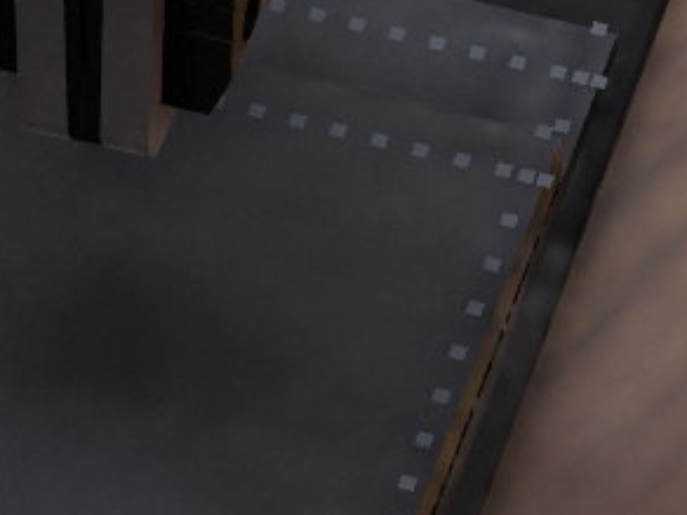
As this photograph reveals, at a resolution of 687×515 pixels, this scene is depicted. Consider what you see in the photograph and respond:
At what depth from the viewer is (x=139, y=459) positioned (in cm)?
60.5

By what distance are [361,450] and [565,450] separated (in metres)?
0.028

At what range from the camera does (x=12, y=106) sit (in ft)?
2.076

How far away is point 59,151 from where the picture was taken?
0.629 metres

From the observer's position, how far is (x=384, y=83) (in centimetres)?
64.3

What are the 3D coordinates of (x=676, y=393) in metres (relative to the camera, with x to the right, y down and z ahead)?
(0.035, 0.014, 0.627)

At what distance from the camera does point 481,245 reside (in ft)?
2.035

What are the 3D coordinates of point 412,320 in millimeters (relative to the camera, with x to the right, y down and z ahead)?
(7, 6, 615)

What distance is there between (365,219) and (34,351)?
0.037m

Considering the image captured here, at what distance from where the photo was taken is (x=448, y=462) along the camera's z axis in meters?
0.610

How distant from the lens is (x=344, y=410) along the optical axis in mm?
608

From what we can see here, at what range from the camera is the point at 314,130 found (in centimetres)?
63.0

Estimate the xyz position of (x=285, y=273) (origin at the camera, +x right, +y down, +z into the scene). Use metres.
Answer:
(-0.006, 0.002, 0.619)

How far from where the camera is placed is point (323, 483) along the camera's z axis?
0.603 metres
